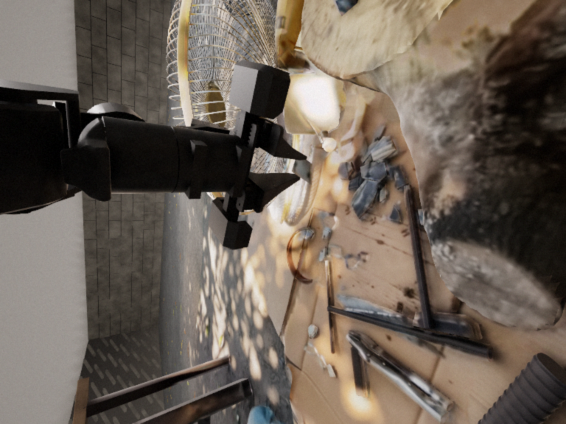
How far apart, point to point, are the surface at (x=75, y=121) and the wooden bench located at (x=80, y=411)? (in cm)
Answer:
119.3
So how far away from us is the wooden bench located at (x=80, y=411) in this picture? (in cm)
Answer:
87.5
quick q: the silver locking pliers located at (x=418, y=388) under 21 cm from the cam?
Answer:
No
So how far away from us is the surface at (x=322, y=152) in this picture? (in cm)
Answer:
63.3
